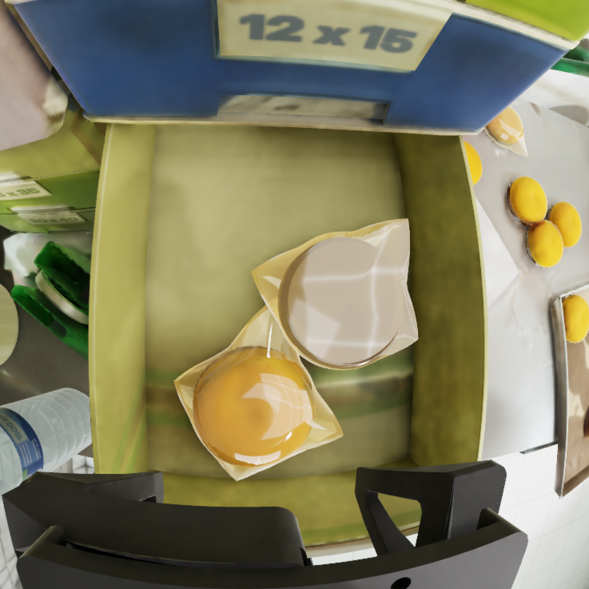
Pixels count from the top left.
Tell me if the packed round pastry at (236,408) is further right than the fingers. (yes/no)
no
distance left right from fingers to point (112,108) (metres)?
0.078 metres to the left
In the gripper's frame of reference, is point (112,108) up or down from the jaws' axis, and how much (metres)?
0.185 metres up
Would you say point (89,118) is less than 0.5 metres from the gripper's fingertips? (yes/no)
yes
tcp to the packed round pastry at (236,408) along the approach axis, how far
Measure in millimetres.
68 millimetres
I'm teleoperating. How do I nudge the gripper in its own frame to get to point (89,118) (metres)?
0.096 metres to the left / 0.186 metres up / 0.019 metres forward
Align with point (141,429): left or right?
left
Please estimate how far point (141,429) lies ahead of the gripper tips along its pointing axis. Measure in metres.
0.091 metres
